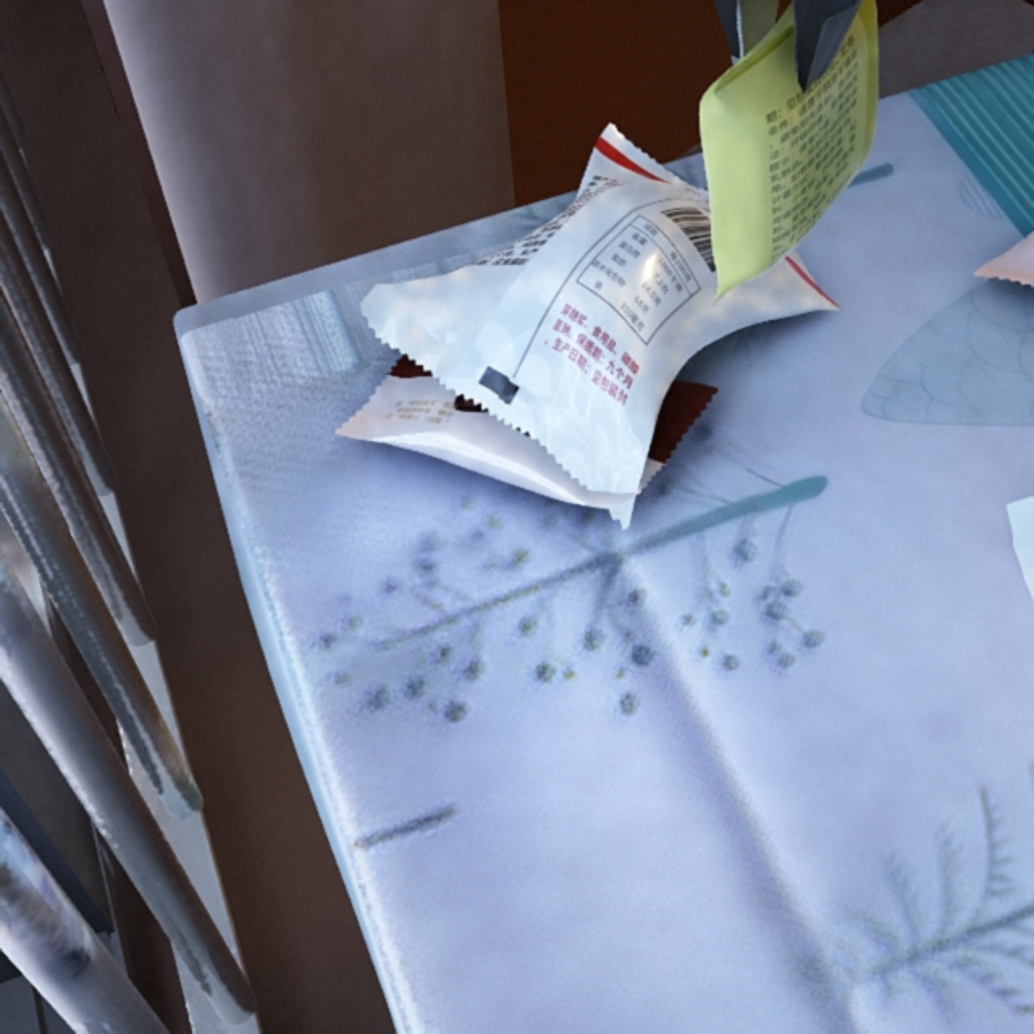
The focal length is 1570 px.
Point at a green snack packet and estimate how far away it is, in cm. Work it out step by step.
Pixel: (828, 130)
Opposite edges: (789, 5), (789, 253)
Apparent size = 253 - 5 = 248 px
Physical size ≈ 4.6 cm
Depth = focal length · physical size / apparent size = 1570 · 4.6 / 248 = 29.1 cm
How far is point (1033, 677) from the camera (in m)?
0.36
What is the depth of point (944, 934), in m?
0.32
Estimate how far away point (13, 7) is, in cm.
138.5
